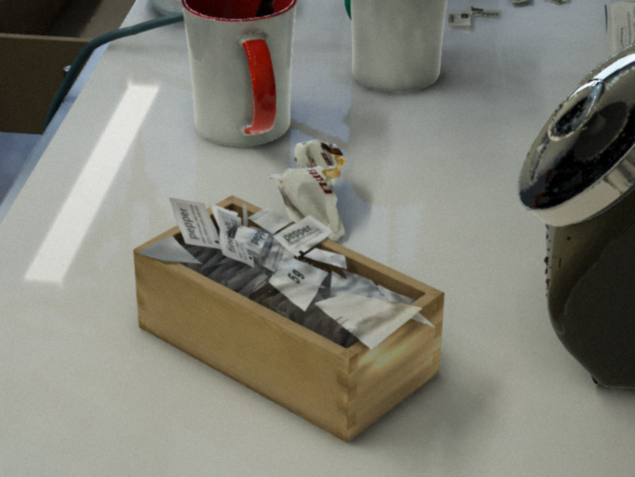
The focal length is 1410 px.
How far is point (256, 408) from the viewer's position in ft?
2.76

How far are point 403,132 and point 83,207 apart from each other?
10.65 inches

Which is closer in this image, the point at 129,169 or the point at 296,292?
the point at 296,292

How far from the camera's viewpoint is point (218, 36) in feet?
3.50

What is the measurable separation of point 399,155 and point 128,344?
12.34 inches

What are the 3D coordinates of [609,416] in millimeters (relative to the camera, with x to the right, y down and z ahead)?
(173, 105, 838)

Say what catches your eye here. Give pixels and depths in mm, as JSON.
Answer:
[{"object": "crumpled wrapper", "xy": [307, 181], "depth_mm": 1002}, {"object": "dark blue cable", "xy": [67, 78], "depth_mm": 1296}, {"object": "packet", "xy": [289, 270], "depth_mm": 849}]

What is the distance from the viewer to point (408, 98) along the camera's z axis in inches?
47.17

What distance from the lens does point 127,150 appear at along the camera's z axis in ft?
3.66

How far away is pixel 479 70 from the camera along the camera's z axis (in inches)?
49.02

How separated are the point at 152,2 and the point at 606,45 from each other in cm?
42.8

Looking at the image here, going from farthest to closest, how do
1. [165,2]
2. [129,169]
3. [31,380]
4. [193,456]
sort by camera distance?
[165,2]
[129,169]
[31,380]
[193,456]

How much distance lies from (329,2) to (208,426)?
2.123ft

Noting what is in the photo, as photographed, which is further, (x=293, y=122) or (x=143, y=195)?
(x=293, y=122)

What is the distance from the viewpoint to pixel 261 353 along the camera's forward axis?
834 millimetres

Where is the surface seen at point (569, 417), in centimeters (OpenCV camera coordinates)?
(14.9, 10.6, 83.7)

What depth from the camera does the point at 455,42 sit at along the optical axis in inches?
51.03

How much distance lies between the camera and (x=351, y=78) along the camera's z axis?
4.038 ft
